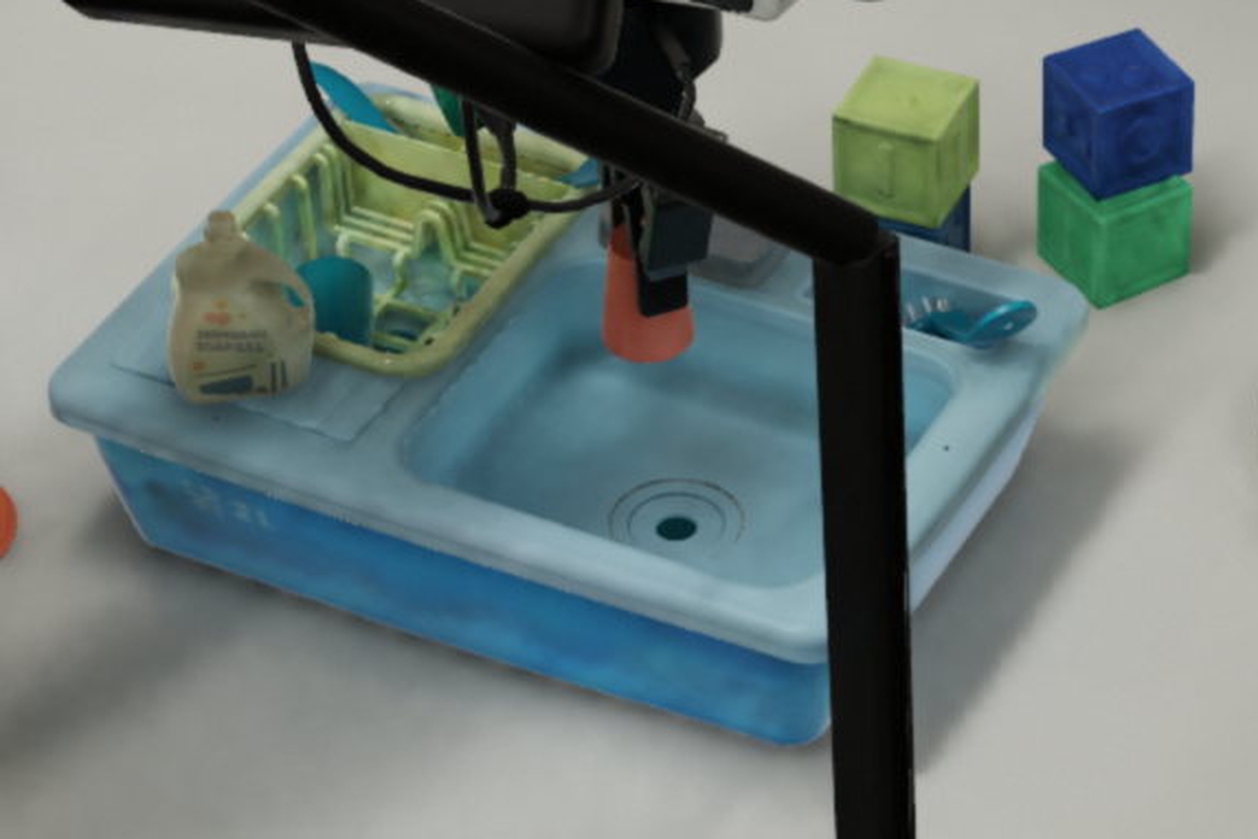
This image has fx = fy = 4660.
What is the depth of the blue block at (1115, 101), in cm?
221.1
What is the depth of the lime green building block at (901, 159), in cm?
222.5
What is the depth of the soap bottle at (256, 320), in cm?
200.6
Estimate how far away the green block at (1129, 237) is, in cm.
225.4
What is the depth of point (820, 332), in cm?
148.4
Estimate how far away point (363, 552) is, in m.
2.006
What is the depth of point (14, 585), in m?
2.079
